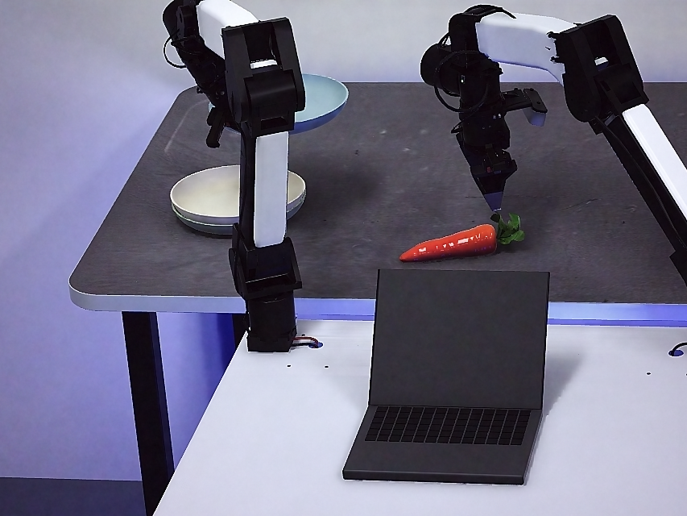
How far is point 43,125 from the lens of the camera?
15.737 feet

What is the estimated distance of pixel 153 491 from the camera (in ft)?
13.877

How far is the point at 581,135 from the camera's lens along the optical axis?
14.422 ft

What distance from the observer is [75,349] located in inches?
195.84

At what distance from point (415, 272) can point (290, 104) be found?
267mm

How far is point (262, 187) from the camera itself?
12.147ft

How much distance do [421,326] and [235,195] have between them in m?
0.674

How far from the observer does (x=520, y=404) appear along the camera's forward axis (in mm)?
3607

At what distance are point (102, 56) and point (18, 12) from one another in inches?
5.98

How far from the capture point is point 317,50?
15.247 ft

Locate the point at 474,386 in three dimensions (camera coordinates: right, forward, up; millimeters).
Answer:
(163, 3625, -160)

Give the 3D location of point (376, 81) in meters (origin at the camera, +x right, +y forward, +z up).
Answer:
(0.053, 4.652, 0.282)

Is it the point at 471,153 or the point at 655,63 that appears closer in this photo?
the point at 471,153

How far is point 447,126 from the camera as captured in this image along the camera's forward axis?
446.5 cm

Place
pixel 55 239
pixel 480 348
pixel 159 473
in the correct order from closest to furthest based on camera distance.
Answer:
pixel 480 348 → pixel 159 473 → pixel 55 239

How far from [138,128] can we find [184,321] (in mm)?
355

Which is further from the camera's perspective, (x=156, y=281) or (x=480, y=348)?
(x=156, y=281)
